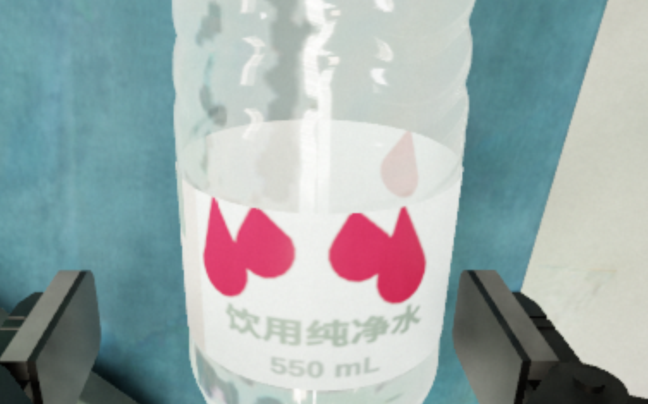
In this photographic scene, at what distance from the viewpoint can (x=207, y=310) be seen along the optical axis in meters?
0.133

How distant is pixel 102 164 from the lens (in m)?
0.174

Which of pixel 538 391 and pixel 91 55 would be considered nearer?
pixel 538 391

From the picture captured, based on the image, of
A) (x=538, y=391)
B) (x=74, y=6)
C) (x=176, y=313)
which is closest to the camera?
(x=538, y=391)

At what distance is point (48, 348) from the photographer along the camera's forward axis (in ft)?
0.359

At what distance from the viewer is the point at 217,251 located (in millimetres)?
124

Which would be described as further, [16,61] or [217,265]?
[16,61]

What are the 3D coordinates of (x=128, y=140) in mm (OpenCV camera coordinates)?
(-56, -18, 172)

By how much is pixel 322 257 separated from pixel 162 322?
10.0 centimetres

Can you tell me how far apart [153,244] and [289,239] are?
8.4cm

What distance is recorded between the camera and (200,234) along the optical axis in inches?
4.98

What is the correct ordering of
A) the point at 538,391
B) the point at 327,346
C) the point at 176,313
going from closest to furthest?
the point at 538,391 < the point at 327,346 < the point at 176,313

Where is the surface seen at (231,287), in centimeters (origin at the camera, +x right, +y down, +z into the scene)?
(-1.9, 1.8, 12.5)

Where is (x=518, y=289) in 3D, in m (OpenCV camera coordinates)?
(0.061, 0.028, 0.200)

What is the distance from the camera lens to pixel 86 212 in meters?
0.180

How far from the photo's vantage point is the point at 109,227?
0.182 m

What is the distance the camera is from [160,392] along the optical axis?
0.208 metres

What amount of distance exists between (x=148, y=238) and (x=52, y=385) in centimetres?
7.7

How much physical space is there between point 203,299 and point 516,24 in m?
0.107

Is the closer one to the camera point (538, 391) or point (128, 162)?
point (538, 391)

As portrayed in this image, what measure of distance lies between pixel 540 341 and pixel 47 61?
0.139 m

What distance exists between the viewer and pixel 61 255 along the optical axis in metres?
0.185
